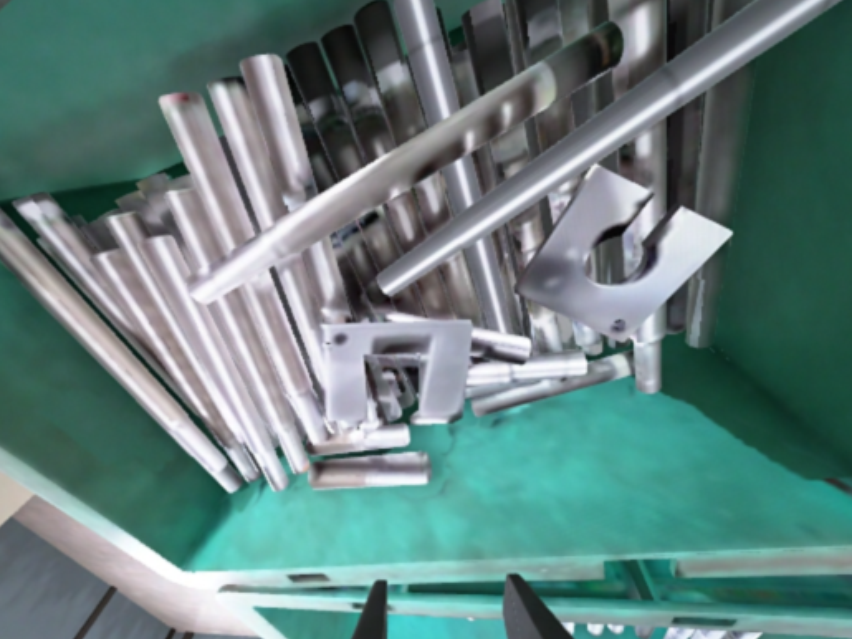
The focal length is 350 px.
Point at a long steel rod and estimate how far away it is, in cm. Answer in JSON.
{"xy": [632, 108], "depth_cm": 8.9}
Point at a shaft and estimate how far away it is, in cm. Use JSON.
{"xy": [258, 368], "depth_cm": 14.0}
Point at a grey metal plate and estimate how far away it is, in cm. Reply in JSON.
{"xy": [452, 365], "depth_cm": 13.5}
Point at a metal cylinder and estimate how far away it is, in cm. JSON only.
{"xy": [482, 345], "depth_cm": 13.6}
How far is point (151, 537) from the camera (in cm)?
16.6
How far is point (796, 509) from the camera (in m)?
0.111
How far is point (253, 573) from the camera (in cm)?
16.6
